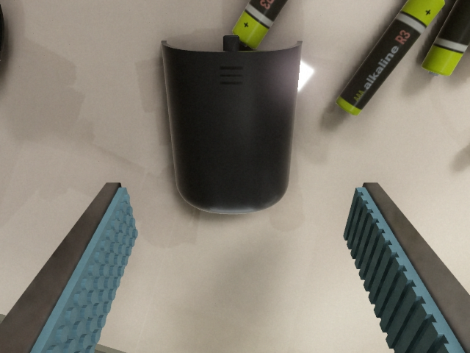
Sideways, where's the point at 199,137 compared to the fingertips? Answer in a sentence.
The TCP must translate sideways to align with the point at 199,137, by 15 millimeters to the left.
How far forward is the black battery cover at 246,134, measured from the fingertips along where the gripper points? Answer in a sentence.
Projected onto the approach axis, the distance from the fingertips to the black battery cover comes to 8 millimeters.
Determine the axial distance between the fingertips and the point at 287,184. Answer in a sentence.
The forward offset of the point at 287,184 from the gripper's fingertips along the approach axis is 22 millimeters.
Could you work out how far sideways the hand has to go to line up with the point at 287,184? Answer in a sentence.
The lateral offset of the point at 287,184 from the gripper fingertips is 21 millimeters to the right.
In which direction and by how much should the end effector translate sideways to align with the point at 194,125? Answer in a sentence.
Seen from the wrist camera, the point at 194,125 is offset from the fingertips by 17 millimeters to the left.
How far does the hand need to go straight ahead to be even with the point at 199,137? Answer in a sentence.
The approach-axis offset between the TCP and the point at 199,137 is 9 millimeters.
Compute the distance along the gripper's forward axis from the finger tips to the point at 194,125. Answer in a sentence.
For the fingertips to be even with the point at 194,125, the arm must advance 10 millimeters.
